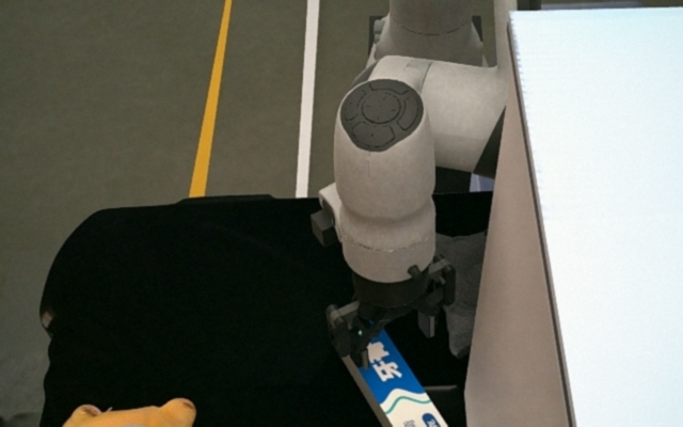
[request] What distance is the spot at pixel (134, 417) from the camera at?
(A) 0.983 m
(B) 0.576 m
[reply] (A)
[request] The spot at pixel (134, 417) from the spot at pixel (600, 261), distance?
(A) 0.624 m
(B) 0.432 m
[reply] (A)
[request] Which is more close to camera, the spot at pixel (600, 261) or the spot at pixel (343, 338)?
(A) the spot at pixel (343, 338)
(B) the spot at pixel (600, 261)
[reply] (B)
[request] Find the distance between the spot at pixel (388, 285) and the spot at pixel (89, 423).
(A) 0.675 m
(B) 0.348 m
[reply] (B)
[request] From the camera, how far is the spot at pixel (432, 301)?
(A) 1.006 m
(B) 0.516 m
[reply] (A)
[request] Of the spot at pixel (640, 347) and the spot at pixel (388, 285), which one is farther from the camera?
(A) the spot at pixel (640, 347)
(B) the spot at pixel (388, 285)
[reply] (B)
